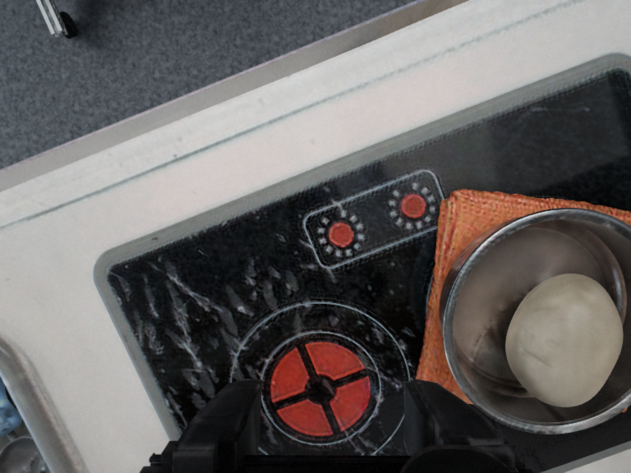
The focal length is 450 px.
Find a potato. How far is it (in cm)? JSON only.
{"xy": [579, 342], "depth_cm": 18.2}
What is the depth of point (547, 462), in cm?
23.7
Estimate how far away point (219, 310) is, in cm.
22.3
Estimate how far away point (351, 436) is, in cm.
23.3
